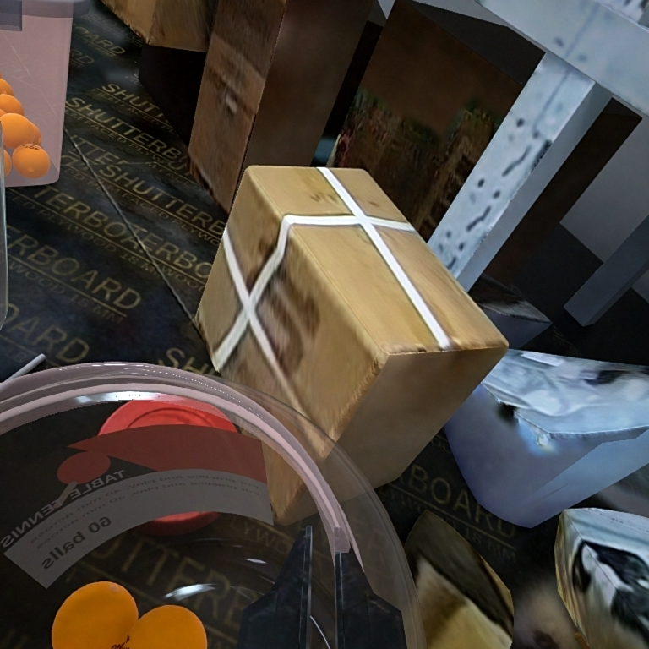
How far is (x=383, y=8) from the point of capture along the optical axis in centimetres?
154.8

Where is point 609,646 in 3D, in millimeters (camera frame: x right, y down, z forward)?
(246, 278, 465)

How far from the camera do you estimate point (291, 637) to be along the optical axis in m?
0.10

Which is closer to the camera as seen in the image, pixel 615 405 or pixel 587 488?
pixel 615 405

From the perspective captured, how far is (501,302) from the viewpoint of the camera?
24.79 inches

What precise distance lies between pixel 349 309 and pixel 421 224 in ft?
0.98

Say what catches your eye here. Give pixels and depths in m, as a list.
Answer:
- strapped brown parcel [389, 324]: 0.382 m

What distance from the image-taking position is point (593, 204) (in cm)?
115.9

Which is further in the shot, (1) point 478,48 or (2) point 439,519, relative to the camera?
(1) point 478,48

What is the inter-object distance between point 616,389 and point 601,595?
17.5 centimetres

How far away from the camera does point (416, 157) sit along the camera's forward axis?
630 millimetres

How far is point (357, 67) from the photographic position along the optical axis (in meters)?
1.06

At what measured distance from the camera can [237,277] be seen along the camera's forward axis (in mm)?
517

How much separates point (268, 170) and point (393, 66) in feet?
0.83

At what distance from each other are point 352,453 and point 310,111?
47.2 cm

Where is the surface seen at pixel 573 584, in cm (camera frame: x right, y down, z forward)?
(22.7, 23.7, 49.0)

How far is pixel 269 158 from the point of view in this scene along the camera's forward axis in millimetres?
727

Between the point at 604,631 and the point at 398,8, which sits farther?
the point at 398,8
